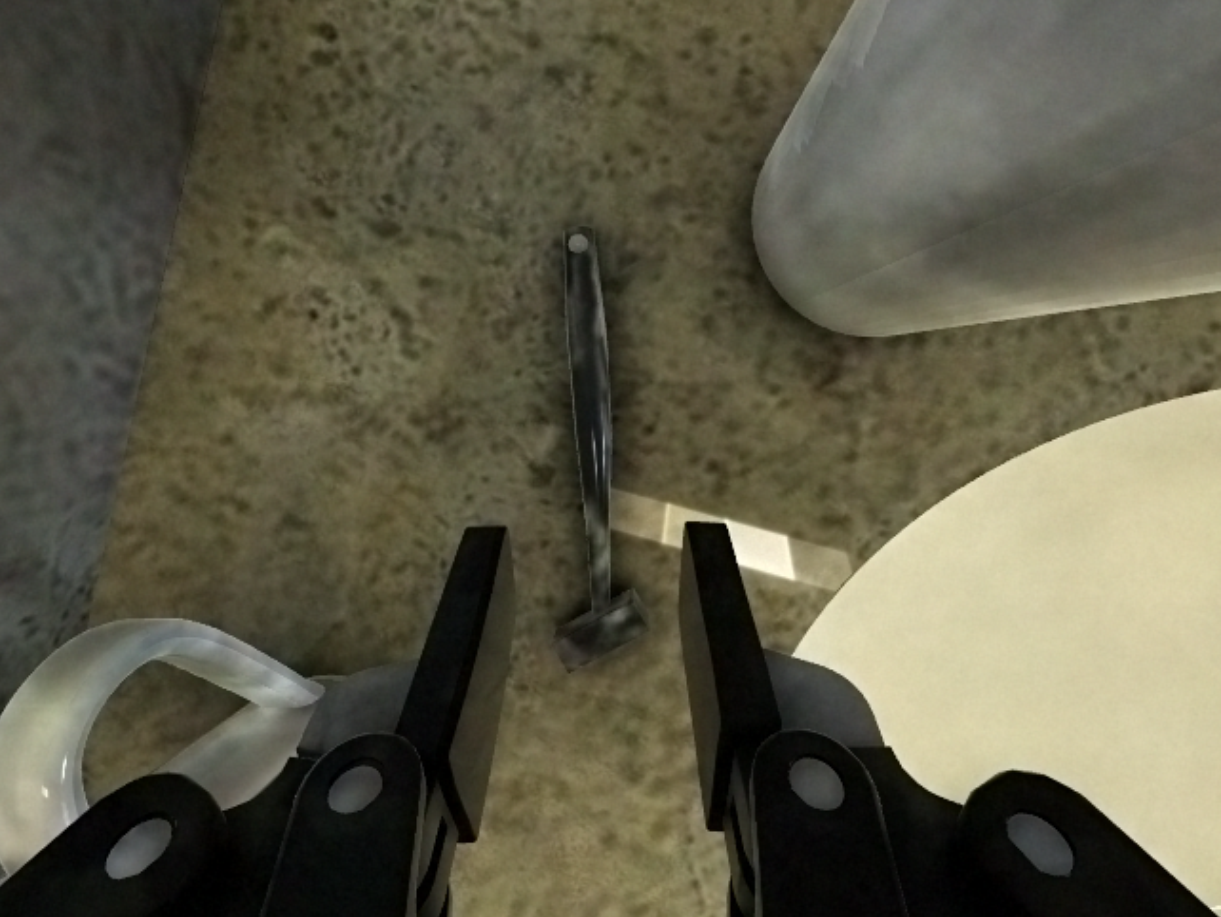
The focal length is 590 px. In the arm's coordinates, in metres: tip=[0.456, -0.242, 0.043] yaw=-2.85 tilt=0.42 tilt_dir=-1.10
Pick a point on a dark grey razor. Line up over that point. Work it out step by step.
Dark grey razor: pixel (626, 615)
Where the gripper would land: (620, 477)
Offset right in the picture ~ 0.003 m
Offset up in the picture ~ -0.039 m
Picture right, in the arm's axes = (cos(yaw), sin(yaw)) = (cos(-2.85), sin(-2.85)) = (-0.958, -0.287)
Picture up, in the arm's axes = (-sin(yaw), cos(yaw)) = (0.287, -0.958)
Move = offset right * picture right + offset up * picture up = 0.003 * (-0.958, -0.287) + (-0.039) * (0.287, -0.958) = (-0.014, 0.037) m
Target = tip + move = (0.456, -0.242) + (-0.014, 0.037) = (0.442, -0.205) m
Distance to move = sqrt((-0.014)**2 + 0.037**2) = 0.040 m
Lined up to begin with (within 0.02 m)? 0.040 >= 0.02, so no
